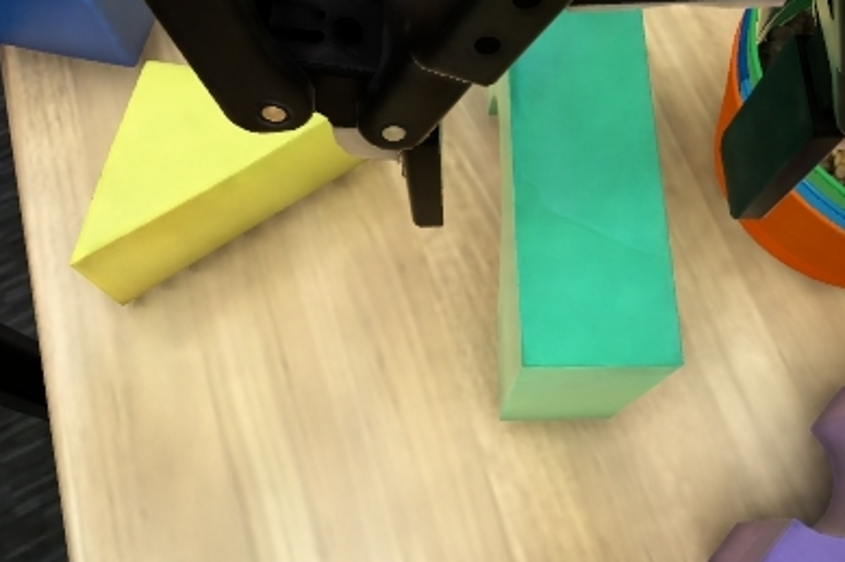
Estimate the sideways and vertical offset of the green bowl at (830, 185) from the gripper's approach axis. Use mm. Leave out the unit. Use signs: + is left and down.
[-69, -11]
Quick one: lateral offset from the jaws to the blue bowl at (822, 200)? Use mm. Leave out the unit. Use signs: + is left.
-70
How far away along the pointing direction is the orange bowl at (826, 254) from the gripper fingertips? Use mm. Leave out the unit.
49
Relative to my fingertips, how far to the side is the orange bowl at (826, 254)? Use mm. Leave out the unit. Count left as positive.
-83
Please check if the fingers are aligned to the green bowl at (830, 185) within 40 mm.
No.
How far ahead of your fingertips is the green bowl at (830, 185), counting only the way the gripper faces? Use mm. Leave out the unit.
15
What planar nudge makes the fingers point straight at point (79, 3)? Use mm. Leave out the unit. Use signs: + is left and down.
[+158, -97]
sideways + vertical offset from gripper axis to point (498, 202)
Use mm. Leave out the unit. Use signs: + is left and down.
[+14, -38]
